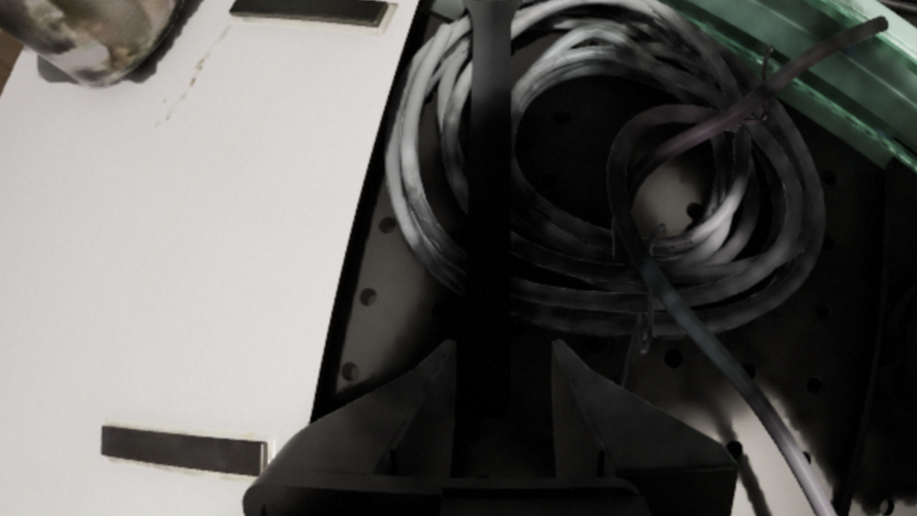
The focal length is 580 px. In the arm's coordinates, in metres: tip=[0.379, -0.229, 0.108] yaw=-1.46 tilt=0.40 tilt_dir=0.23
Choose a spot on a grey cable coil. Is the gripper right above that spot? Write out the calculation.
Grey cable coil: pixel (721, 104)
Going straight down, the gripper lands at: (508, 367)
Error right in the picture ≈ 0.070 m
Error up in the picture ≈ 0.082 m
Picture right, in the arm's axes = (cos(yaw), sin(yaw)) = (cos(-1.46), sin(-1.46)) = (0.111, -0.994)
Picture up, in the arm's axes = (-sin(yaw), cos(yaw)) = (0.994, 0.111)
Move = error right * picture right + error up * picture up = 0.070 * (0.111, -0.994) + 0.082 * (0.994, 0.111) = (0.089, -0.060) m
New position = tip + move = (0.379, -0.229) + (0.089, -0.060) = (0.468, -0.289) m
Length of the move = sqrt(0.089^2 + (-0.060)^2) = 0.107 m
Lined up (within 0.02 m)? 0.107 >= 0.02, so no
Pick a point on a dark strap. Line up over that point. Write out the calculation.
Dark strap: pixel (491, 108)
Going straight down, the gripper lands at: (508, 367)
Error right in the picture ≈ -0.004 m
Error up in the picture ≈ 0.078 m
Picture right, in the arm's axes = (cos(yaw), sin(yaw)) = (cos(-1.46), sin(-1.46)) = (0.111, -0.994)
Picture up, in the arm's axes = (-sin(yaw), cos(yaw)) = (0.994, 0.111)
Move = error right * picture right + error up * picture up = -0.004 * (0.111, -0.994) + 0.078 * (0.994, 0.111) = (0.077, 0.013) m
New position = tip + move = (0.379, -0.229) + (0.077, 0.013) = (0.456, -0.216) m
Length of the move = sqrt(0.077^2 + 0.013^2) = 0.078 m
Lined up already (within 0.02 m)? 0.078 >= 0.02, so no
